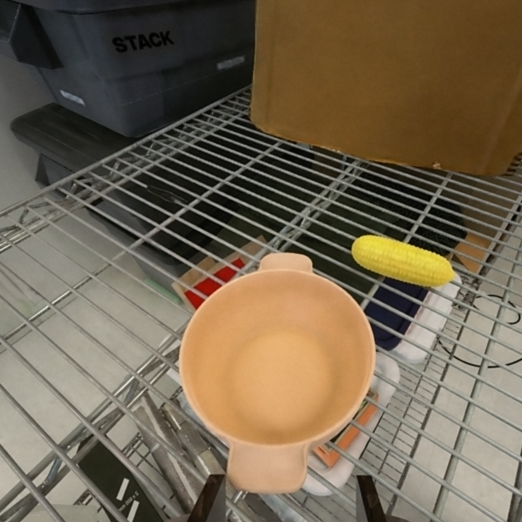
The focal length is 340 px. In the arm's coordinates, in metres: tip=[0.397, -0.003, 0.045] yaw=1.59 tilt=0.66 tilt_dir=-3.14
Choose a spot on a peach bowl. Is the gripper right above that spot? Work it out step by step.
Peach bowl: pixel (254, 341)
Spot straight below the gripper: (292, 503)
Gap right in the image ≈ -0.032 m
Gap up in the image ≈ 0.102 m
Image right, in the arm's axes = (cos(yaw), sin(yaw)) = (cos(1.59), sin(1.59)) = (-0.019, 1.000)
Image up, in the arm's axes = (-sin(yaw), cos(yaw)) = (-1.000, -0.019)
Move = gap right × image right + gap up × image up = -0.032 × (-0.019, 1.000) + 0.102 × (-1.000, -0.019) = (-0.101, -0.034) m
New position = tip + move = (0.397, -0.003) + (-0.101, -0.034) = (0.296, -0.037) m
Distance to move = √((-0.101)² + (-0.034)²) = 0.107 m
Lined up (within 0.02 m)? 0.107 ≥ 0.02, so no
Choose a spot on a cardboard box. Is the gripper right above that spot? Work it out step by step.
Cardboard box: pixel (412, 91)
Spot straight below the gripper: (292, 503)
Gap right in the image ≈ 0.132 m
Gap up in the image ≈ 0.383 m
Image right, in the arm's axes = (cos(yaw), sin(yaw)) = (cos(1.59), sin(1.59)) = (-0.019, 1.000)
Image up, in the arm's axes = (-sin(yaw), cos(yaw)) = (-1.000, -0.019)
Move = gap right × image right + gap up × image up = 0.132 × (-0.019, 1.000) + 0.383 × (-1.000, -0.019) = (-0.386, 0.125) m
New position = tip + move = (0.397, -0.003) + (-0.386, 0.125) = (0.011, 0.122) m
Distance to move = √((-0.386)² + 0.125²) = 0.406 m
Lined up (within 0.02 m)? 0.406 ≥ 0.02, so no
